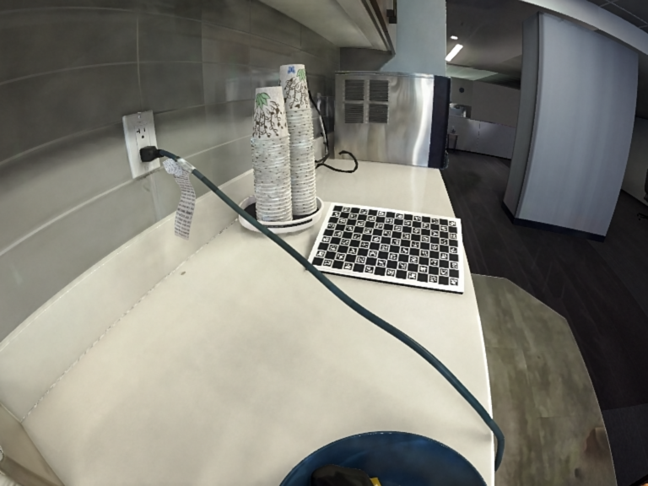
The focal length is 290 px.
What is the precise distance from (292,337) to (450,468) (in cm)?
27.4

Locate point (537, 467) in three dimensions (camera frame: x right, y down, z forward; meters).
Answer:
(0.906, 0.952, 0.690)

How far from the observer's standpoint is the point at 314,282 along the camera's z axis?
1.667 ft

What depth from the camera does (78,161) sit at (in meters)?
0.302

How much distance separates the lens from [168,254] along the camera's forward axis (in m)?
0.517

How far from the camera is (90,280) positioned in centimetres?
34.0

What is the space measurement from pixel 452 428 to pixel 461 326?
17.8 cm

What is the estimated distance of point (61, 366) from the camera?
0.274 meters

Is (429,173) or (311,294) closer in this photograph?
(311,294)

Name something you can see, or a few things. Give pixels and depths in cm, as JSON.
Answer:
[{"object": "power cord", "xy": [179, 171], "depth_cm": 40.9}, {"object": "checkerboard calibration board", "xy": [349, 254], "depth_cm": 54.9}]

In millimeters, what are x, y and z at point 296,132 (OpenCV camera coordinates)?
(-64, -259, 629)

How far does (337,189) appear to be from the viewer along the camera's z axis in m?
0.958

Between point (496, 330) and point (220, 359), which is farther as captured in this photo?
point (496, 330)

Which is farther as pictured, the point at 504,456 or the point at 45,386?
the point at 504,456

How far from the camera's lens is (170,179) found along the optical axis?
51.2 centimetres

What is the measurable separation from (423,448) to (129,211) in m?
0.543

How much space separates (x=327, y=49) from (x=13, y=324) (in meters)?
1.616

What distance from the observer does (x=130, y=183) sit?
41.4 centimetres
